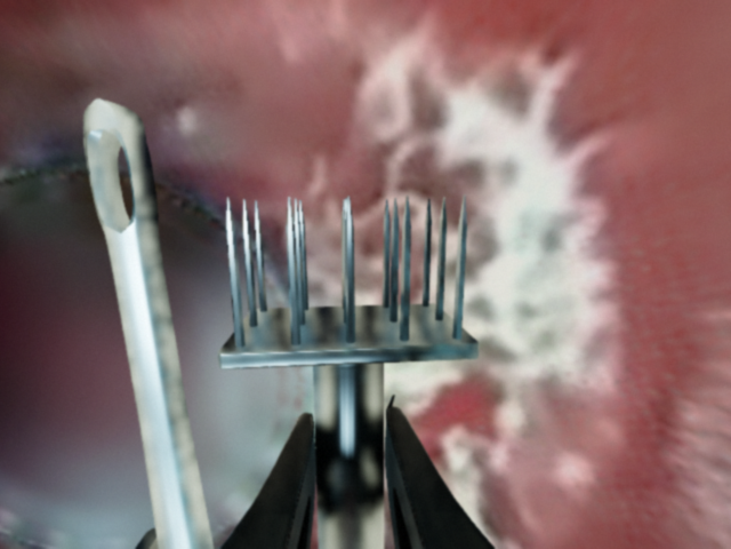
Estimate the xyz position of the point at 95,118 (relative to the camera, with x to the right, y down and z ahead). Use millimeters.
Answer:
(-99, -57, 116)

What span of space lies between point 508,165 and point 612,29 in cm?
4.3

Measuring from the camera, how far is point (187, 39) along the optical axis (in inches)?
4.69

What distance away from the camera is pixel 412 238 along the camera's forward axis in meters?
0.14

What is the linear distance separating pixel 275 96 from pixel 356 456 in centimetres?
13.2

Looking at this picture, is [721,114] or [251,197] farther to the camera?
[251,197]

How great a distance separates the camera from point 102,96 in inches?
4.97

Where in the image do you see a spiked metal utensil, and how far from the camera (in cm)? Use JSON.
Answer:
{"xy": [351, 334], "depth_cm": 6.9}

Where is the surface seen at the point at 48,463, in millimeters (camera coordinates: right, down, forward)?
(-149, 88, 147)

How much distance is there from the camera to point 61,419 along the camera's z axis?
144 millimetres

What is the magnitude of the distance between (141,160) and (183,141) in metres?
0.02

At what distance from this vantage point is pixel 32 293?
135 mm

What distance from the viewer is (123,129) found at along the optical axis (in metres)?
0.12

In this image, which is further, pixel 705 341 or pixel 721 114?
pixel 705 341

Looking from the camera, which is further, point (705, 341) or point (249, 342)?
point (705, 341)

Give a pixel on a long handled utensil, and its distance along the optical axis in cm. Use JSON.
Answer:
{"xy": [141, 259], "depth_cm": 12.0}

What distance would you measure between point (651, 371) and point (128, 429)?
216 millimetres

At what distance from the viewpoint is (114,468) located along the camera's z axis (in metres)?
0.15

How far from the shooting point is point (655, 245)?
4.35 inches
